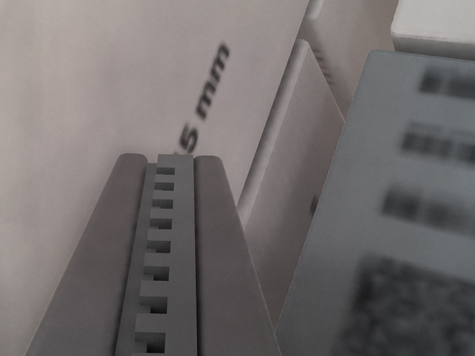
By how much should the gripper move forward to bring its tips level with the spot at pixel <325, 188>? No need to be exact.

5 cm

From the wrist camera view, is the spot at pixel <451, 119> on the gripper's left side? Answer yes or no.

No

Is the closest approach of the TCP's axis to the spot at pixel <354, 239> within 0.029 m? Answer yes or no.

No

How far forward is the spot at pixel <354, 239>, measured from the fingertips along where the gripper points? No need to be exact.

4 cm

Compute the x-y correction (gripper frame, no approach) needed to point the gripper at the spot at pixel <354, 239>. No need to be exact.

Right by 4 cm, down by 2 cm

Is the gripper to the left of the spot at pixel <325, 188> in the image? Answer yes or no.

Yes

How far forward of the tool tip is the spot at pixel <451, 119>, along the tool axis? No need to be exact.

5 cm

